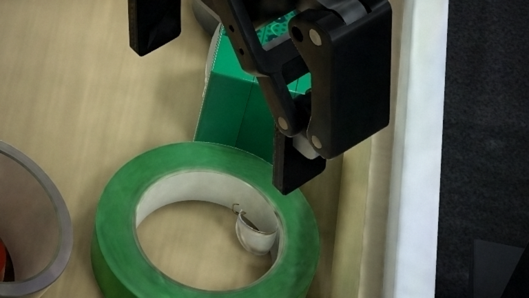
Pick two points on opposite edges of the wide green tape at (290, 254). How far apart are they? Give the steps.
Physical size ~ 11.7 cm
Opposite edges: (95, 219), (316, 219)
Apparent size = 316 - 95 = 221 px
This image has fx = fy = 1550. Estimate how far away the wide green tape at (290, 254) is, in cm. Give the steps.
Distance from the camera = focal length * physical size / apparent size = 1550 * 11.7 / 221 = 82.1 cm
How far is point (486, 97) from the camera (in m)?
1.957
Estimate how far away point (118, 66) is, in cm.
89.7
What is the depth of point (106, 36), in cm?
91.0
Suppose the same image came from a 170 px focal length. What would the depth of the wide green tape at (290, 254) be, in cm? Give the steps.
Distance from the camera = focal length * physical size / apparent size = 170 * 11.7 / 221 = 9.0 cm
